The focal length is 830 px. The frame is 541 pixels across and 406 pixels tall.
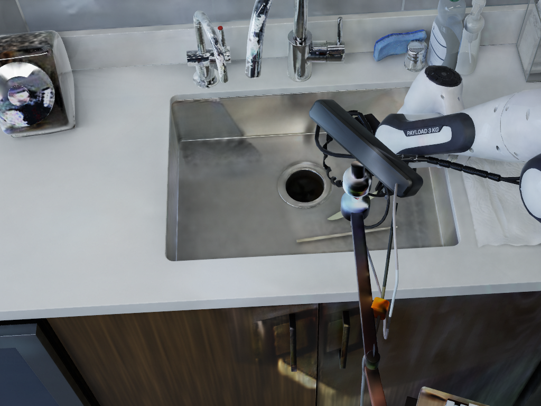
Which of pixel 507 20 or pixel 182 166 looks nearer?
pixel 507 20

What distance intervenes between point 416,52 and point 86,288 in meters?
0.84

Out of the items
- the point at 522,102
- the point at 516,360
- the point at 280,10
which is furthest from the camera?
the point at 516,360

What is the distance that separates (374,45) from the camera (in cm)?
178.7

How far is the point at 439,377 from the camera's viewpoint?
6.348 ft

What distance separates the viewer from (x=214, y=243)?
1787 mm

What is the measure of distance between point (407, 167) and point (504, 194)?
0.67 m

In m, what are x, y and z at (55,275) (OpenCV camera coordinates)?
(-0.407, 0.137, 1.566)

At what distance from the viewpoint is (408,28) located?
1.78 metres

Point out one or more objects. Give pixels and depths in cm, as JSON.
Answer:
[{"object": "blue sponge", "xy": [387, 45], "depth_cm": 177.4}, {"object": "faucet", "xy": [332, 53], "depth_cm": 173.9}, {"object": "green capped dish soap bottle", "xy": [452, 19], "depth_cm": 165.1}]

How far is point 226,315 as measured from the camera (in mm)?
1603

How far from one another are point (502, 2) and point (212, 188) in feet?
2.45

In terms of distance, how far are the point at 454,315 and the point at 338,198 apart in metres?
0.37

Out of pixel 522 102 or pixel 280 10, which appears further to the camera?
pixel 280 10

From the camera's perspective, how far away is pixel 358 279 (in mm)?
1054

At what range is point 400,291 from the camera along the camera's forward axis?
1.53m

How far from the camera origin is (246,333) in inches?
66.07

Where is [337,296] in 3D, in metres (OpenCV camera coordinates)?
(0.125, 0.173, 1.534)
